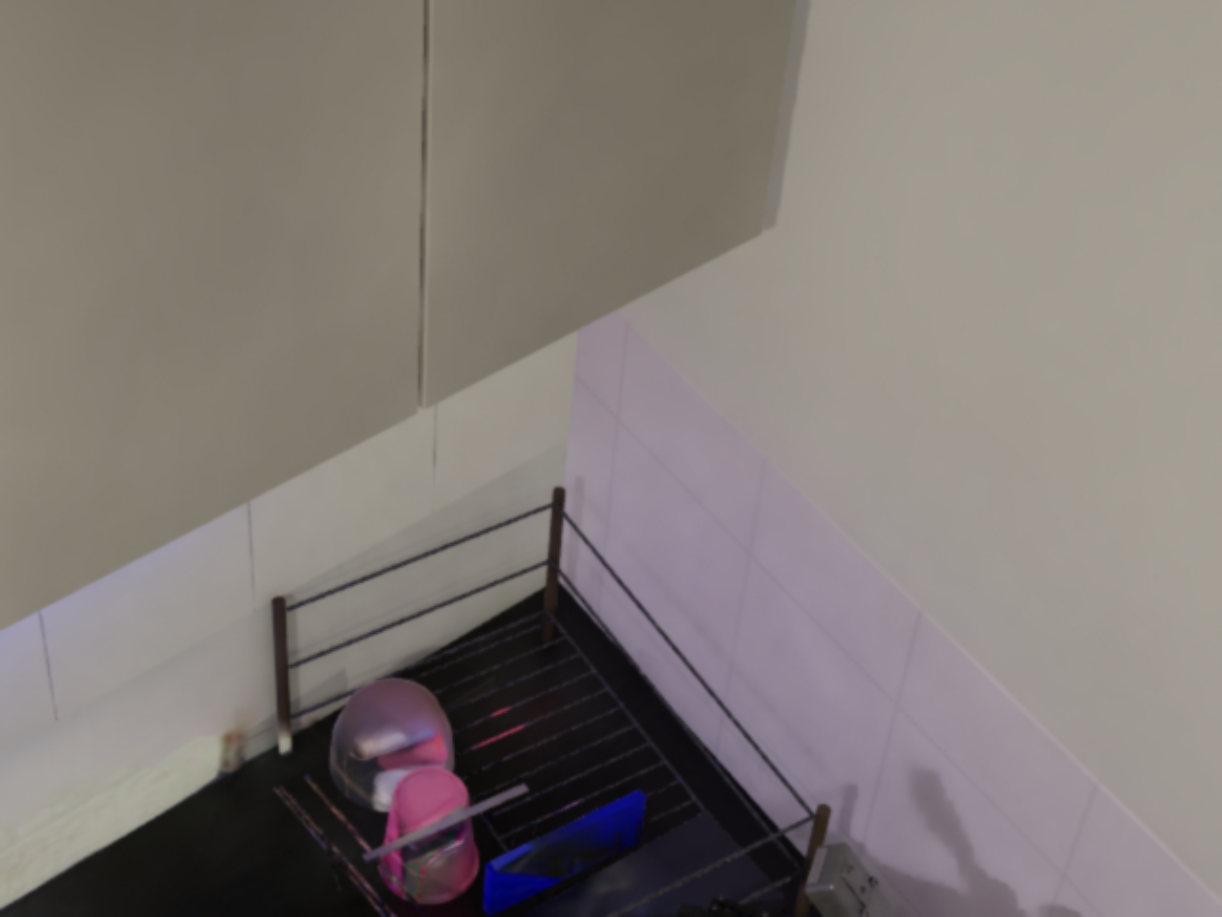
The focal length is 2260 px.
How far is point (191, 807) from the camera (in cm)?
208.8
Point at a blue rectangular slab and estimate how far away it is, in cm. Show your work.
Location: (556, 860)
Opposite edges: (483, 892), (643, 811)
Apparent size = √((643 - 483)² + (892 - 811)²) = 179 px
Real size ≈ 16.1 cm
Depth = focal length × real size / apparent size = 2260 × 16.1 / 179 = 203.3 cm
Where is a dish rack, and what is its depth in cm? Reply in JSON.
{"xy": [283, 725], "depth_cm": 210.5}
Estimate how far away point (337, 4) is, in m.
1.275
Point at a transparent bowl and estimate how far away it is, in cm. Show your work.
Location: (371, 755)
Opposite edges: (332, 776), (440, 707)
Apparent size = √((440 - 332)² + (776 - 707)²) = 128 px
Real size ≈ 11.8 cm
Depth = focal length × real size / apparent size = 2260 × 11.8 / 128 = 208.3 cm
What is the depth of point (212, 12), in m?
1.215
